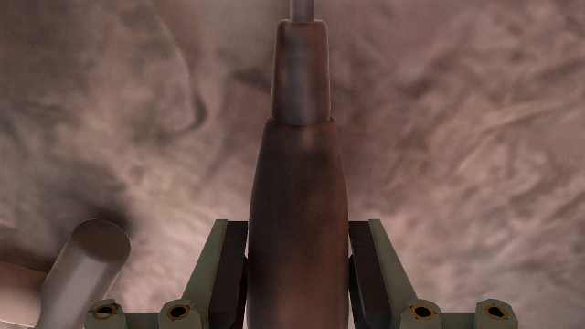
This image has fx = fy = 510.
Comparing how far pixel (254, 327) and pixel (279, 75) are from the camera, the farther is pixel (254, 327).
The camera sees the long screwdriver located at (299, 286) at a depth of 16.8 cm.
The distance between the lens and pixel (298, 166) is 15.8 cm.
Pixel (254, 188) sits 17.1 cm from the camera.
From the viewpoint of this photo, pixel (264, 168) is 16.4 cm away.
